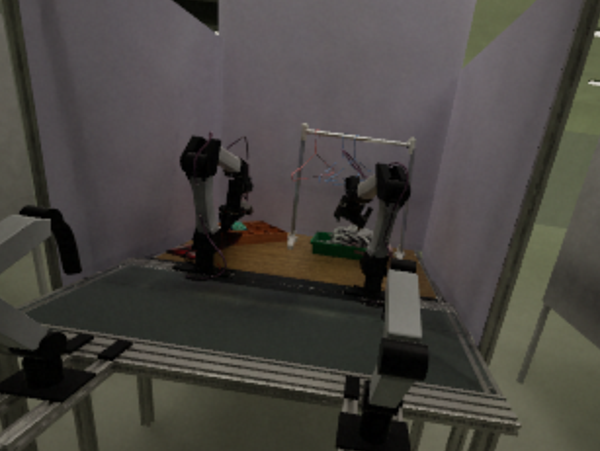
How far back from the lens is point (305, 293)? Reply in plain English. The range from the camera to point (305, 293) is 1151 mm.
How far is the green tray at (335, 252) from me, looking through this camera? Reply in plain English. The distance from the camera to the green tray at (335, 252) comes out to 1609 mm.
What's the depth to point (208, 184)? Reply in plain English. Looking through the camera, point (208, 184) is about 1192 mm away.
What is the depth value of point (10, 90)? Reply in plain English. From where the picture was taken, point (10, 90) is about 2178 mm away.
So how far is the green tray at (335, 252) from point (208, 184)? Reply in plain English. The green tray at (335, 252) and point (208, 184) are 674 mm apart.
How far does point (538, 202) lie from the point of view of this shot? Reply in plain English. Measured from the camera, point (538, 202) is 778 mm away.
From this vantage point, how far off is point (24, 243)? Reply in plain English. Relative to the camera, point (24, 243) sits at a depth of 597 mm.
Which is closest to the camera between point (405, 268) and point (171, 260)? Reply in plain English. Depth-wise, of point (405, 268) and point (171, 260), the nearer is point (405, 268).
